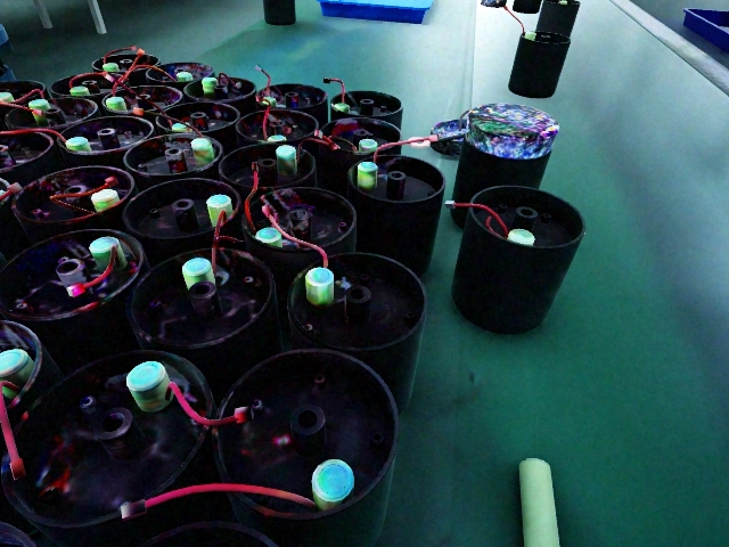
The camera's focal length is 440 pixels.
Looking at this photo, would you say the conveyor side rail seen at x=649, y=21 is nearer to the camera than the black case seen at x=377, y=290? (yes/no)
No

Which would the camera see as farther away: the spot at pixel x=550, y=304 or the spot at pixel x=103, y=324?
The spot at pixel x=550, y=304

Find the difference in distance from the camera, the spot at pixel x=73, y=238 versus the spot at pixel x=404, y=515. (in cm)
4.0 centimetres

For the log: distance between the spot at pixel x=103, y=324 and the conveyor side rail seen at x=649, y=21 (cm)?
152.5 centimetres

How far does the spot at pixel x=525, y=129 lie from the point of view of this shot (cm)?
34.4 centimetres

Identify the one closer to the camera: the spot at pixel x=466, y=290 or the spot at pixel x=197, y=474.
The spot at pixel x=197, y=474

